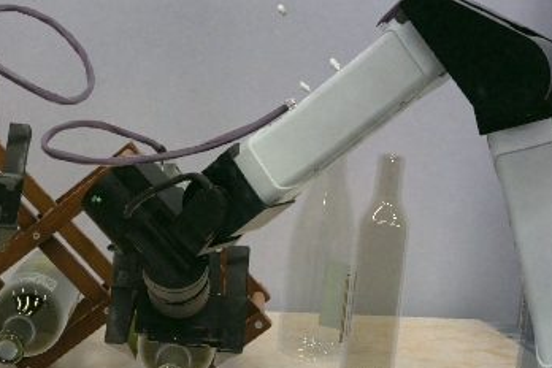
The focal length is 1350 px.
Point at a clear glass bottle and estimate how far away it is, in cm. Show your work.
Position in the image: (386, 214)
Edges: (350, 275), (404, 281)
Apparent size = √((404 - 350)² + (281 - 275)²) = 54 px
Actual size ≈ 5.4 cm
Distance from the camera = focal length × actual size / apparent size = 1350 × 5.4 / 54 = 135.0 cm
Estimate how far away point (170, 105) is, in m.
1.689
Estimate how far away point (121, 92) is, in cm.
167.3
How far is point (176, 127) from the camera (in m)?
1.698
